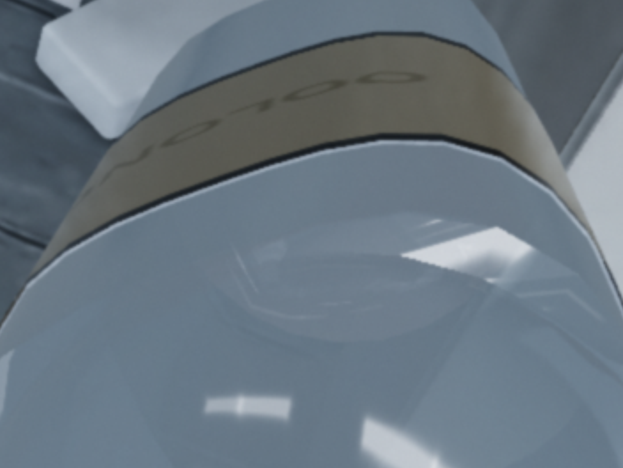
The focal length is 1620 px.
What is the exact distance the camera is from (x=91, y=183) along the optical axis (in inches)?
7.19

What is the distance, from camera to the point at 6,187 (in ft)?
3.346

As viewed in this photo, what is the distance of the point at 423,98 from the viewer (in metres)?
0.162

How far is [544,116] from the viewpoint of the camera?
0.560 metres

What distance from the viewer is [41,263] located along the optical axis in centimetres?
15.6

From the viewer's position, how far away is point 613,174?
47.2 centimetres

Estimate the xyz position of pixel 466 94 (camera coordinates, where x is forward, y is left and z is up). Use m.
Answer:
(0.169, -0.016, 0.015)

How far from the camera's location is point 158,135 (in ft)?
0.596

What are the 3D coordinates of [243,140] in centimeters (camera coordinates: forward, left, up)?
(16.1, 0.7, 0.9)

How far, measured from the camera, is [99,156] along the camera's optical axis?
41.59 inches

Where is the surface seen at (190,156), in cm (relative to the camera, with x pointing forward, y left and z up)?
(16.3, 1.2, 0.8)

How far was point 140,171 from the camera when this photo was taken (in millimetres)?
167
